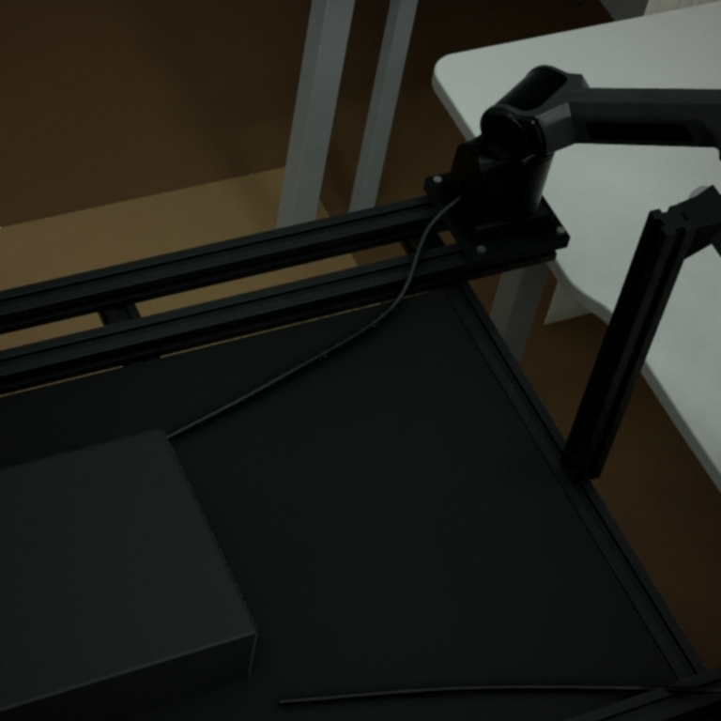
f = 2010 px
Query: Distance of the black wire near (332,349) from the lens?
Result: 6.5 feet.
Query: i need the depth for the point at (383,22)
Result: 12.0 feet.
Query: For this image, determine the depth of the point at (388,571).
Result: 6.0 feet.
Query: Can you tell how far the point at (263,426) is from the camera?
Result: 6.3 feet.
